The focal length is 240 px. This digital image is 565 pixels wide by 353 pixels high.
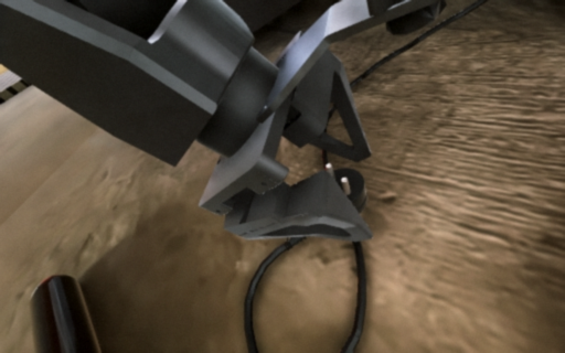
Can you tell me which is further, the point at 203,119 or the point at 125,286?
the point at 125,286

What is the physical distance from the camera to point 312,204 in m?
0.095

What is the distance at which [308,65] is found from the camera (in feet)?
0.283

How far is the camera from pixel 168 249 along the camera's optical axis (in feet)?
0.721

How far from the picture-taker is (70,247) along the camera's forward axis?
0.257 meters

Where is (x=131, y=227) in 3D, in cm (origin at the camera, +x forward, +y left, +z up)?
(25.0, 15.9, -5.4)

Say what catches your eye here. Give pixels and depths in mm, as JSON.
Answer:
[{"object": "power cord", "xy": [360, 263], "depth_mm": 161}]

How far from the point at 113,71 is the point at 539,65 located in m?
0.347

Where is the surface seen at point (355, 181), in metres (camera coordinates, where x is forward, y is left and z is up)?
(0.165, -0.051, -0.003)

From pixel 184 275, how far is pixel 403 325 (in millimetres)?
166

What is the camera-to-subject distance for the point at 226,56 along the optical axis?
9.1cm

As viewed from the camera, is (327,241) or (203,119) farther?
(327,241)

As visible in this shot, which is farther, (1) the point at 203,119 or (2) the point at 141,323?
(2) the point at 141,323

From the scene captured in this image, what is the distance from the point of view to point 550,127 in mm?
188

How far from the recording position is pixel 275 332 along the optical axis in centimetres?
15.6

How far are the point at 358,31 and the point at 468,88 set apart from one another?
0.752ft

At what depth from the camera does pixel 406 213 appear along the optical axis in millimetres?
179

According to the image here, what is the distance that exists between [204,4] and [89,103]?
2.35 inches
